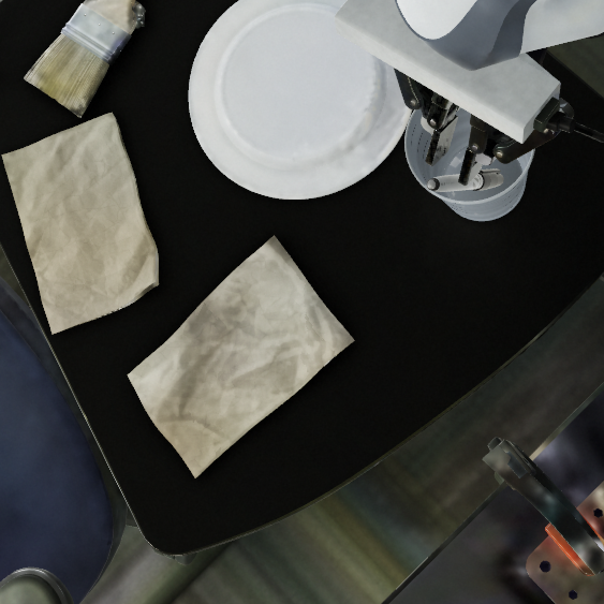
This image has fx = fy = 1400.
Input: distance from camera to the beige rectangular sheet at pixel 264,305 in millimetres?
Output: 1113 millimetres
Input: Distance of the paintbrush at pixel 117,14 from the lens in millimetres?
Output: 1181 millimetres
Input: Please tell me whether pixel 96,530 or pixel 106,443 is farther from the camera.
Output: pixel 96,530
Input: Please report the distance between the lens and pixel 186,59. I need it in millimetres.
Output: 1175 millimetres
Input: nearer the camera? pixel 416,89 or pixel 84,234
Output: pixel 416,89
Input: Can you see whether pixel 481,479 or pixel 43,528 is farther from the camera?
Output: pixel 481,479
